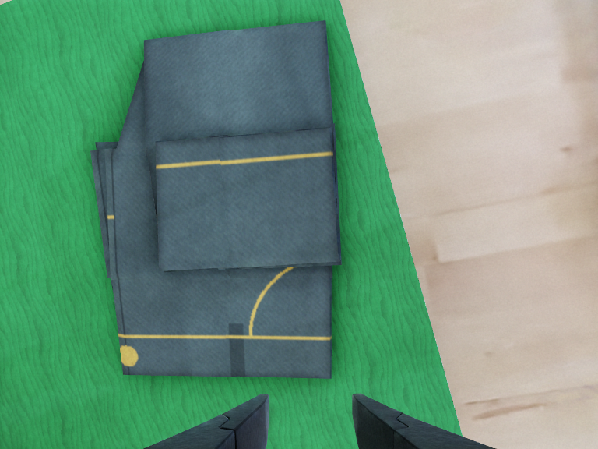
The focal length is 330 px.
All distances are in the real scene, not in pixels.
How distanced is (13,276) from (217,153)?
19.4 cm

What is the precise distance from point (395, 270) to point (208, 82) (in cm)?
18.0

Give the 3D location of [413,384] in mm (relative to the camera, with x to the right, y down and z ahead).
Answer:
(81, 112, 230)

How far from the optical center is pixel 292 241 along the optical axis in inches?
8.00

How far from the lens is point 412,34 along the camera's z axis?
1.019 ft

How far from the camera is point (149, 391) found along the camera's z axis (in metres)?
0.246

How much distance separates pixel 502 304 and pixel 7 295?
426 millimetres

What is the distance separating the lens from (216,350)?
226 millimetres

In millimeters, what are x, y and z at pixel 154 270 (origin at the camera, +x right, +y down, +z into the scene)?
(-97, 31, 219)

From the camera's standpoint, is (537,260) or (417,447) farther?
(537,260)

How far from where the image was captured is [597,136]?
0.301 m

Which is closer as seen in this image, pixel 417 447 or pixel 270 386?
pixel 417 447

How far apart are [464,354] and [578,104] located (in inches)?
10.08

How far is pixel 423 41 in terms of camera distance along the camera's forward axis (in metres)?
0.310

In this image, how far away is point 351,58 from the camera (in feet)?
0.736

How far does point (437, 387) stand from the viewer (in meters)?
0.229

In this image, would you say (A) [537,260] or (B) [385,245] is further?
(A) [537,260]

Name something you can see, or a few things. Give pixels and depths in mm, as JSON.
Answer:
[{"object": "denim trousers", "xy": [231, 142], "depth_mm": 202}]
